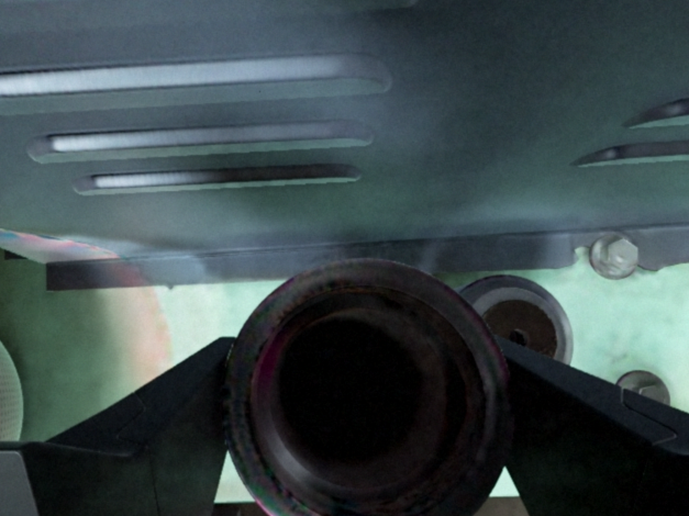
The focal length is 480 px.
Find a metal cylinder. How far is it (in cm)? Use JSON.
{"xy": [515, 289], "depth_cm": 19.1}
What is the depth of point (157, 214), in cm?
21.8
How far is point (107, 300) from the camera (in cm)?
29.5
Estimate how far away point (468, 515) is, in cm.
8.4
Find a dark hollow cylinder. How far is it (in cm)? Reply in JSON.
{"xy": [326, 404], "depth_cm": 15.9}
